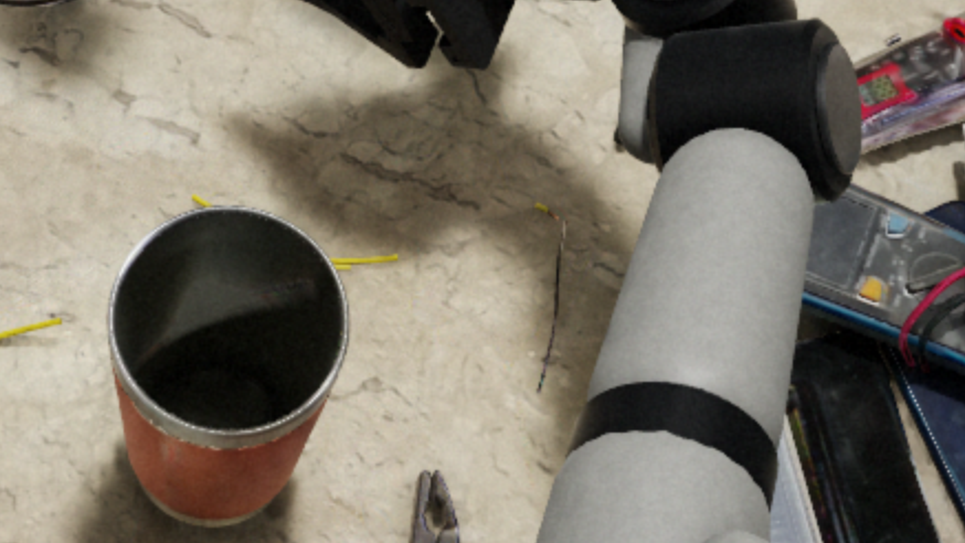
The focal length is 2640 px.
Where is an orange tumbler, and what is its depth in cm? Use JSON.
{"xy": [199, 369], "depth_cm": 108.7}
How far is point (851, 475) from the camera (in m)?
1.095
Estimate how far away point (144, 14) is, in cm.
116.9
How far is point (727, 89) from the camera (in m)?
0.894
